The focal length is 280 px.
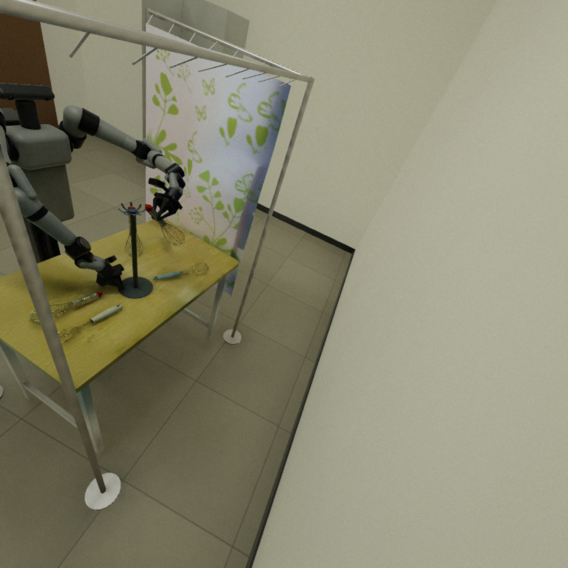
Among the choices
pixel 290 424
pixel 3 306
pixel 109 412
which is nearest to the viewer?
pixel 3 306

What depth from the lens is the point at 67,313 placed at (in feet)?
3.534

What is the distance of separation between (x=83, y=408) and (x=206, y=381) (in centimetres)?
79.7

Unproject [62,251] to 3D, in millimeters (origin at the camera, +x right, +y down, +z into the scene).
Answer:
(-1797, -267, 2265)

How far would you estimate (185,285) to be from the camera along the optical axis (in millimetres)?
1378

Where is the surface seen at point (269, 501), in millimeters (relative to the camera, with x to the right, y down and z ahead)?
(-73, 1097, 1406)

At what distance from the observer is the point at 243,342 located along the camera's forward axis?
7.048 ft

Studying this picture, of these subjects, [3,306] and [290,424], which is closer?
[3,306]

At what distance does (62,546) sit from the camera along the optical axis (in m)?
1.125

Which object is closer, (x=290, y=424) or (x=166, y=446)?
(x=166, y=446)

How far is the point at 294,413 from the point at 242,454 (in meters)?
0.423

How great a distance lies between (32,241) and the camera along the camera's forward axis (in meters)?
1.398

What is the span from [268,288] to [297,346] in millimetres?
692

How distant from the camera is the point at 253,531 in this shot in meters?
1.341

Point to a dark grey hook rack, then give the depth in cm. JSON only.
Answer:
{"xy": [144, 286], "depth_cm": 128.6}

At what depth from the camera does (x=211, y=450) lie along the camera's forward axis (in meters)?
1.539

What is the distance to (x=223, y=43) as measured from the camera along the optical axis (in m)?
1.162

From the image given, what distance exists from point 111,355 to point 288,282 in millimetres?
2006
